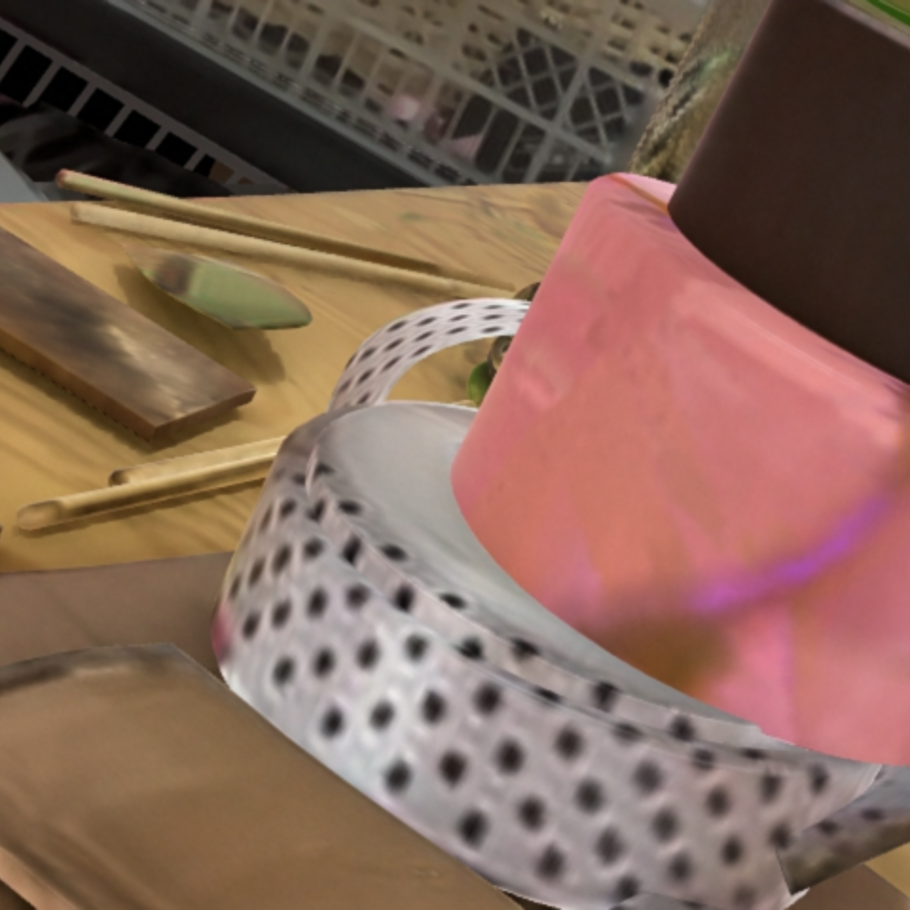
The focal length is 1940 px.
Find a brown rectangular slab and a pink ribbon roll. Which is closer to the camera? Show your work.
Brown rectangular slab: at (65, 321), depth ≈ 28.9 cm
Pink ribbon roll: at (852, 596), depth ≈ 19.8 cm
Comparison: 19.8 < 28.9
Closer: pink ribbon roll
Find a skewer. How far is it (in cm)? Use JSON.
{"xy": [200, 476], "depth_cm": 26.4}
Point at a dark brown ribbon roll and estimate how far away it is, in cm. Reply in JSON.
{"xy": [878, 260], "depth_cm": 19.8}
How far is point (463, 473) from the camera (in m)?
0.219
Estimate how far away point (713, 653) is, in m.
0.199
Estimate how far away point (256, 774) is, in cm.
18.9
